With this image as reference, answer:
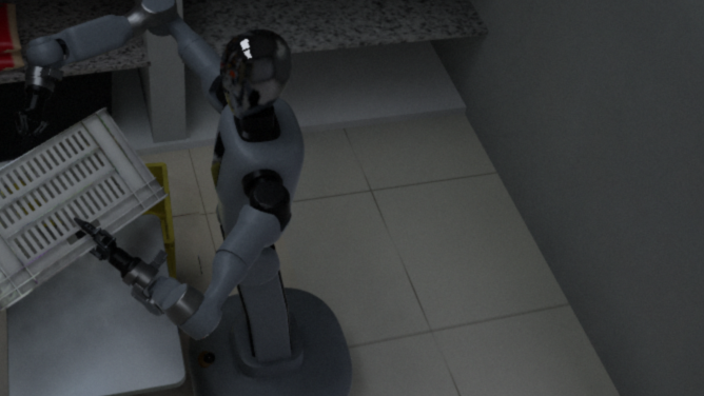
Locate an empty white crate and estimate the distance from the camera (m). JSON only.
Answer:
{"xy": [101, 194], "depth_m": 2.340}

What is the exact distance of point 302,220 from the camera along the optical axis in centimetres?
385.2

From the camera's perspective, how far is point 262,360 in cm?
295.1

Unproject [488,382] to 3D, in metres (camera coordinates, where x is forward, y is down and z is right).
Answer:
(3.405, 0.718, 0.530)

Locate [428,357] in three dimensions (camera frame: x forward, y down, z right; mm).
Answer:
(3451, 628, 301)

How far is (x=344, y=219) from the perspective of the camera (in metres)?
3.885

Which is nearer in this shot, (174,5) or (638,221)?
(174,5)

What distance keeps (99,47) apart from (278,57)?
65.7cm

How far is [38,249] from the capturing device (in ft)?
7.269

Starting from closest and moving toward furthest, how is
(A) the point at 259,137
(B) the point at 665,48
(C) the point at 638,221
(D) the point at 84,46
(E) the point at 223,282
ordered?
(E) the point at 223,282, (A) the point at 259,137, (D) the point at 84,46, (B) the point at 665,48, (C) the point at 638,221

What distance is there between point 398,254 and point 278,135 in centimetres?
164.0

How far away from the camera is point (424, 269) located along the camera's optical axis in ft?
12.301

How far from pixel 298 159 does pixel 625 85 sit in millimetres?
1443

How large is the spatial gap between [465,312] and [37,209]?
6.330 ft

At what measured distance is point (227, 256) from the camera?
6.714ft

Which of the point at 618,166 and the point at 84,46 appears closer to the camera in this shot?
the point at 84,46

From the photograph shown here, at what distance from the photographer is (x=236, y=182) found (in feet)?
7.400

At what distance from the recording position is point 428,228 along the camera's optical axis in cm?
391.0
